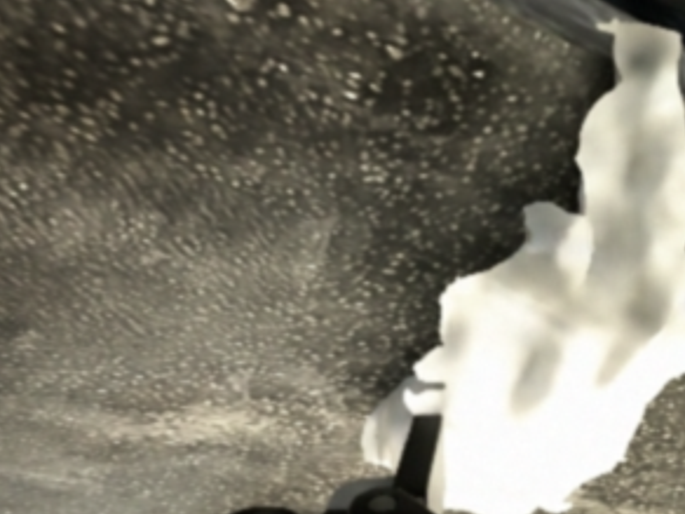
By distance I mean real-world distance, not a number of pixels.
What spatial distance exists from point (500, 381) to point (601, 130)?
0.237 feet

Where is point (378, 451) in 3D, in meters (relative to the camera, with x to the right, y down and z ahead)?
(0.015, 0.066, 0.214)

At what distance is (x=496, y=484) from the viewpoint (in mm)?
173

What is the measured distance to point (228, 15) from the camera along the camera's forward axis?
15.5 centimetres

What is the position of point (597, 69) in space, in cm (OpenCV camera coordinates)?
(6.2, -4.4, 14.5)

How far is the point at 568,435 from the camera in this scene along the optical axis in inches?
6.59

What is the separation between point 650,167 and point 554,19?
0.041 metres

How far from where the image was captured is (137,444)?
0.307 m

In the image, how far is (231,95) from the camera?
0.169 meters

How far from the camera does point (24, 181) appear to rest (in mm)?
202

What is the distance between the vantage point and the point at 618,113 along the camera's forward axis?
5.32 inches

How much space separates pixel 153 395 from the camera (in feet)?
0.902

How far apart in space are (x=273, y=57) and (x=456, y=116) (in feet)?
0.146

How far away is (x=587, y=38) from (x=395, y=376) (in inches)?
5.64
